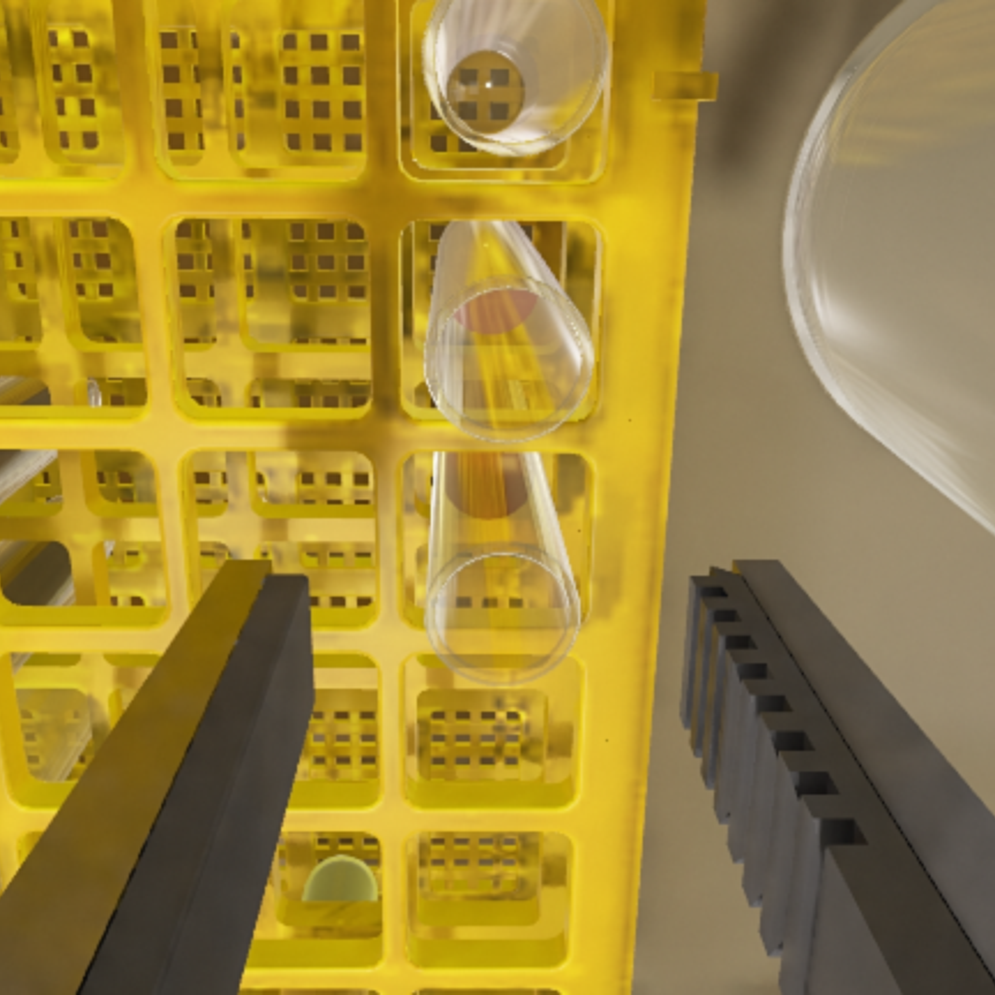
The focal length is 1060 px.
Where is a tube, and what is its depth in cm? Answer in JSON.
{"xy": [517, 579], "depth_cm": 10.2}
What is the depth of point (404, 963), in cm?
11.4
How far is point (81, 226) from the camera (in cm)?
14.7
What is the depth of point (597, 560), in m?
0.099
